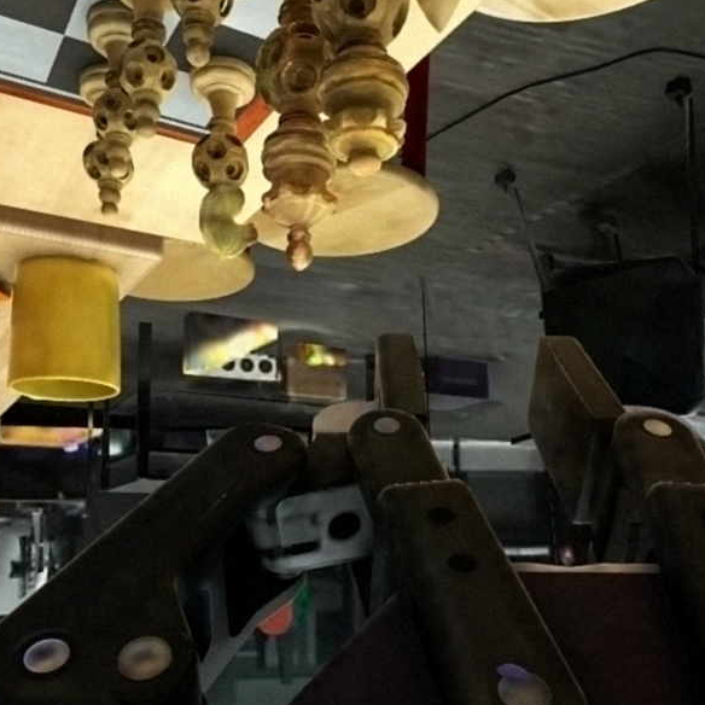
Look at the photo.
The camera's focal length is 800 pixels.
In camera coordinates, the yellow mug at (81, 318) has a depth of 0.629 m.
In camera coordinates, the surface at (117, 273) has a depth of 0.685 m.
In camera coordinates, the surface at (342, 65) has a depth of 0.247 m.
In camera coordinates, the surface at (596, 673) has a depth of 0.081 m.
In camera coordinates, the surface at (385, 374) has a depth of 0.146 m.
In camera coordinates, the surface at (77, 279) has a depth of 0.638 m.
